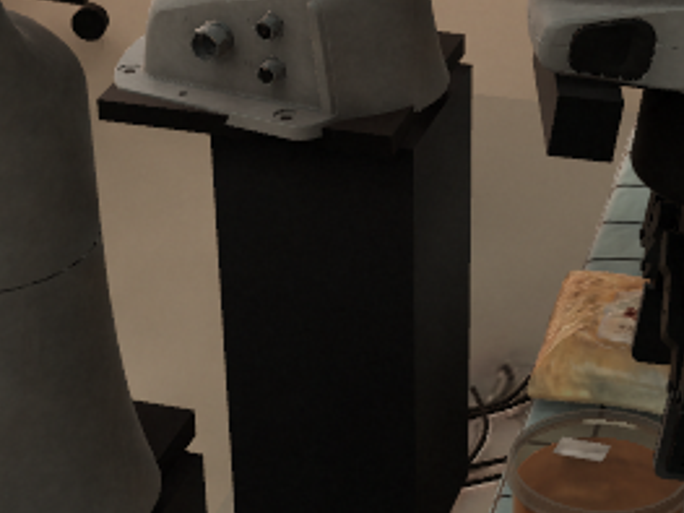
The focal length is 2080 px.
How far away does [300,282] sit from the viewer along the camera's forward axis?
141.1 centimetres

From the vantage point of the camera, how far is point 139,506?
3.174 ft

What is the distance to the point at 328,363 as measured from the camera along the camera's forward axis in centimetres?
143.5

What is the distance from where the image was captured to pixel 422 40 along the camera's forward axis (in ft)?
4.460

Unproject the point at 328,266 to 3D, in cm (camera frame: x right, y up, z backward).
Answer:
(-0.9, -0.7, -139.8)

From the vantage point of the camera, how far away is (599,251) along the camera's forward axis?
1.206m

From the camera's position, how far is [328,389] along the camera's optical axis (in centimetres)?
144.6

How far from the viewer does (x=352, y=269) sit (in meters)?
1.393

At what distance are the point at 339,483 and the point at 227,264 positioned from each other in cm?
18.3

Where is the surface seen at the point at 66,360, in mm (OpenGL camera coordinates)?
(-121, -46, -914)

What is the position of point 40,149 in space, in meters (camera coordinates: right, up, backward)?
(-0.124, 0.044, -0.865)

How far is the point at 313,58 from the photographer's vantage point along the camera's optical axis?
132.8 cm

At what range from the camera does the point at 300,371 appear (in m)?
1.446
